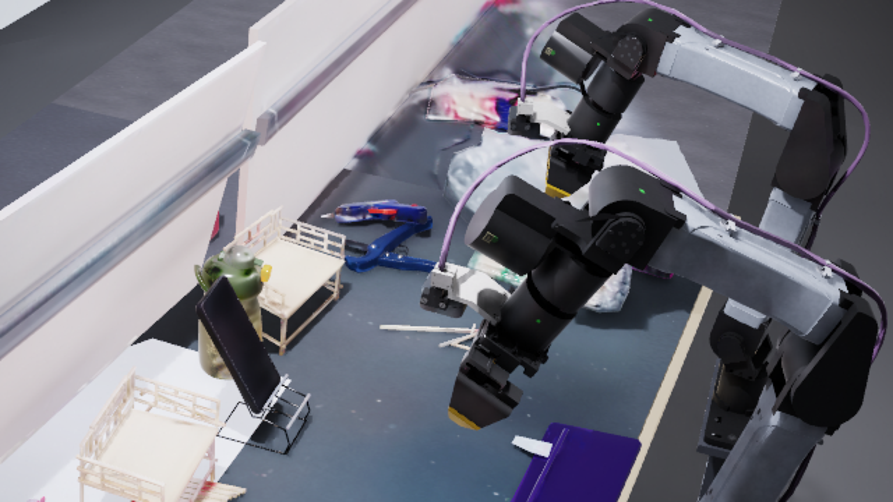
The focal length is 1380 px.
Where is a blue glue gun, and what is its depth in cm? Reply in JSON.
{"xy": [352, 211], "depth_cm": 217.2}
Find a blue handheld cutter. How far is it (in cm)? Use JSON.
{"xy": [395, 261], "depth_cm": 208.1}
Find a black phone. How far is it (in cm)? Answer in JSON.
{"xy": [228, 332], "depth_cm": 165.3}
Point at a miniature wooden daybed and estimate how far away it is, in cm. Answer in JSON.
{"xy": [130, 469], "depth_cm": 153.1}
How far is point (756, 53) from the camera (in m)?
1.63
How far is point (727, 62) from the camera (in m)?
1.63
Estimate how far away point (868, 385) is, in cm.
326.8
